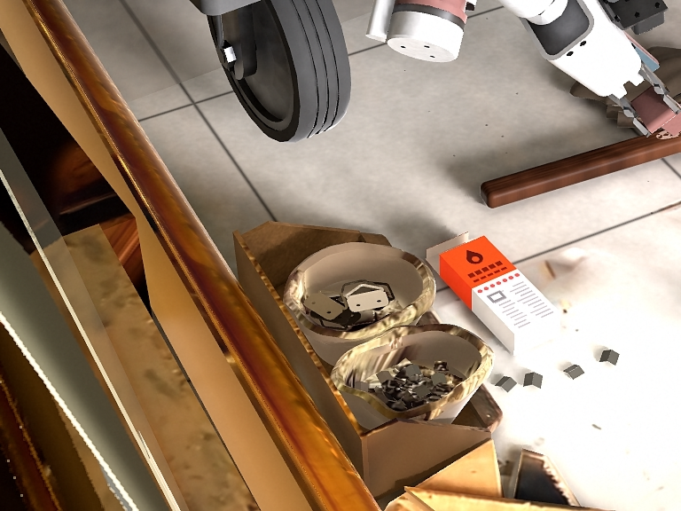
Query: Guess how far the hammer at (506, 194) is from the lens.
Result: Depth: 1.36 m.
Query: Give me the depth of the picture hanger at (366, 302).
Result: Roughly 1.24 m.
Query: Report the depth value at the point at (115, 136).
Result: About 1.37 m.
